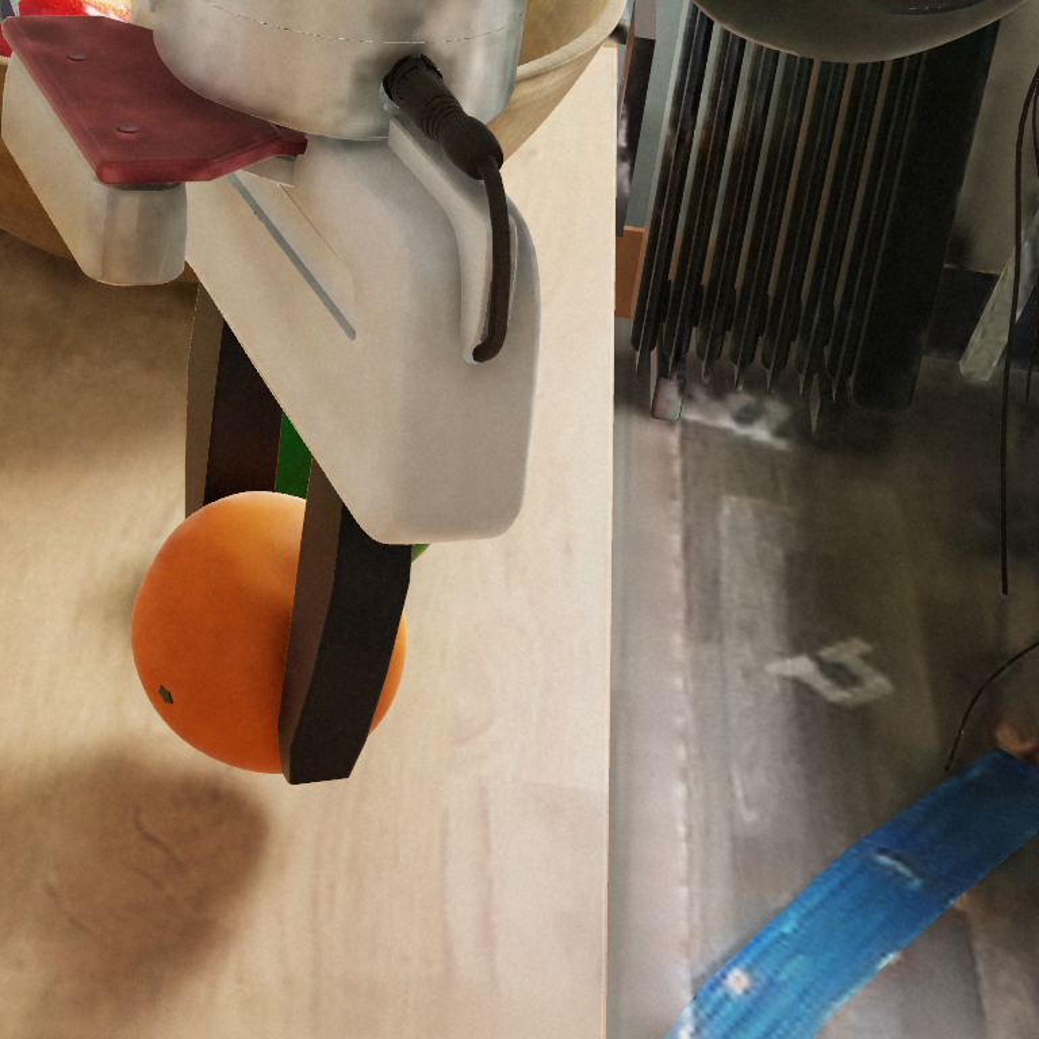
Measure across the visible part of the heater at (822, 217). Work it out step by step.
Physical span ≈ 28.3 cm
Edge pixels: (652, 188), (949, 239)
Span in the image = √((949 - 652)² + (239 - 188)²) = 301 px
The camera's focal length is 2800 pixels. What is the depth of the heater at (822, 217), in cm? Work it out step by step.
Distance = focal length × physical span / span in the image = 2800 × 28.3 / 301 = 263.3 cm
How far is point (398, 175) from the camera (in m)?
0.618
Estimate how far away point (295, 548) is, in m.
0.718
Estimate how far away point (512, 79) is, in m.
0.660
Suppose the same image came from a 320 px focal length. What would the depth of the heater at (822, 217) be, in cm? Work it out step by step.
Distance = focal length × physical span / span in the image = 320 × 28.3 / 301 = 30.1 cm
